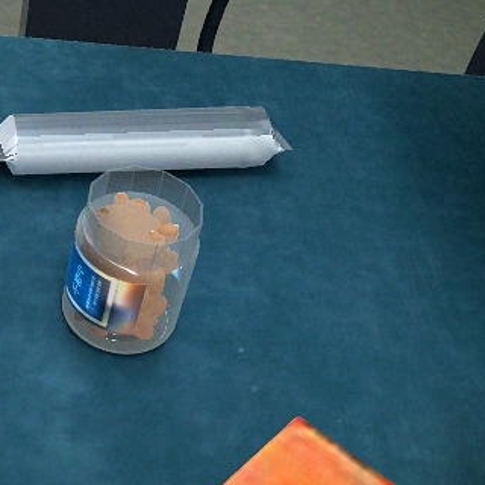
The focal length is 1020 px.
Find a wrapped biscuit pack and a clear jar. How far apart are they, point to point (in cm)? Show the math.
Wrapped biscuit pack: pixel (172, 143), depth ≈ 65.3 cm
Clear jar: pixel (161, 223), depth ≈ 54.0 cm
Gap in the image plane ≈ 5.5 cm
Depth gap = 65.3 − 54.0 = 11.3 cm
Total distance = √(gap in the image plane² + depth gap²) = √(5.5² + 11.3²) = 12.6 cm
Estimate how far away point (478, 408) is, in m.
0.57
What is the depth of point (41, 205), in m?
0.64
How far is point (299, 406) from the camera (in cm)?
55.1
